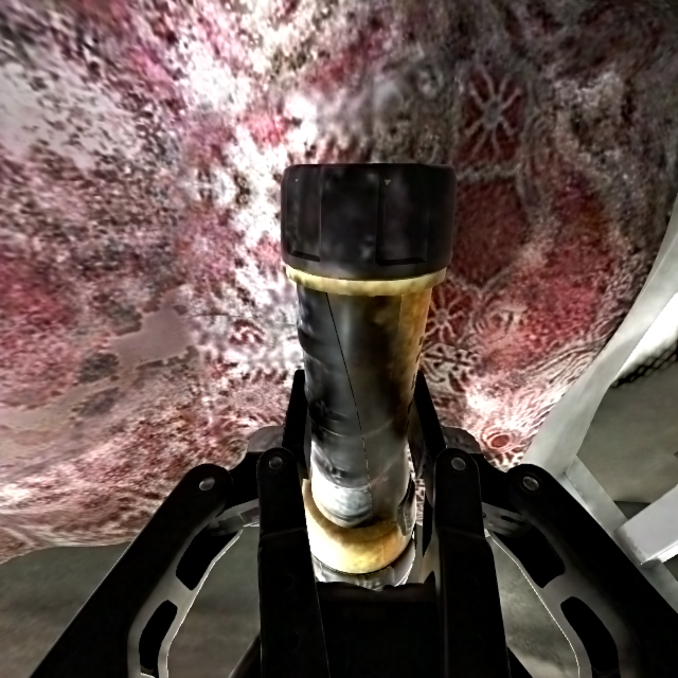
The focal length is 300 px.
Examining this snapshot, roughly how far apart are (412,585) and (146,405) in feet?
0.482

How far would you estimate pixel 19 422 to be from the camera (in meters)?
0.123

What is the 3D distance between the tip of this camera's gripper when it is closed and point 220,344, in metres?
0.079

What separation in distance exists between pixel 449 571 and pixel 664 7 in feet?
0.626

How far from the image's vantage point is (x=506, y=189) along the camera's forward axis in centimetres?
12.5

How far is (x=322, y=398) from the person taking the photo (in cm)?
10.3

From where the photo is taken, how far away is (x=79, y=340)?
0.123m

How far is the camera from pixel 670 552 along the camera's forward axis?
7.31 inches

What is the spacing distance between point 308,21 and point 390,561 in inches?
8.35

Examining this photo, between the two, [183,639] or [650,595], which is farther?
[183,639]

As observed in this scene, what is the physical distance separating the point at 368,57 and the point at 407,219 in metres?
0.078

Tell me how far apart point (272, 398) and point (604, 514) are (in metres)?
0.260

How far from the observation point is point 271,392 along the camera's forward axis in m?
0.186

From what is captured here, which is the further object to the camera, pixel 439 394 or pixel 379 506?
pixel 439 394

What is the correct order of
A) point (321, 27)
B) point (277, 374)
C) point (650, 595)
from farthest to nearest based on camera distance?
1. point (277, 374)
2. point (321, 27)
3. point (650, 595)

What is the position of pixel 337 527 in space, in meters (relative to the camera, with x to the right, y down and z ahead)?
(-0.001, 0.083, 0.132)

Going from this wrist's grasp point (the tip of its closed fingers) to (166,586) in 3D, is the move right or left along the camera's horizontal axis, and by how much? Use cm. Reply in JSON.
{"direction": "left", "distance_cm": 4.9}

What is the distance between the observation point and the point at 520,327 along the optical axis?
0.473 ft

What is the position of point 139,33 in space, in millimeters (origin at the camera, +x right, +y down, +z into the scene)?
(-64, -98, 96)

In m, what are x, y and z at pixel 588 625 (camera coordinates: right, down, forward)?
(0.063, 0.072, 0.075)

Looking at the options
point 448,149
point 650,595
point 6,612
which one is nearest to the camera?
point 650,595

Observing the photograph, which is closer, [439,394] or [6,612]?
[439,394]

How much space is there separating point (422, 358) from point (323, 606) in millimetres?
128

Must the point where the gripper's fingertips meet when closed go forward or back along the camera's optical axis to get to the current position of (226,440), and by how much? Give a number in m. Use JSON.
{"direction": "forward", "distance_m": 0.074}

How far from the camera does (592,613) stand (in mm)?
77

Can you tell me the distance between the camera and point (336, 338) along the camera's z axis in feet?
0.286

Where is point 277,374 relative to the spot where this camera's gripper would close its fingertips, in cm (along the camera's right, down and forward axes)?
(-4.5, 0.2, 4.4)
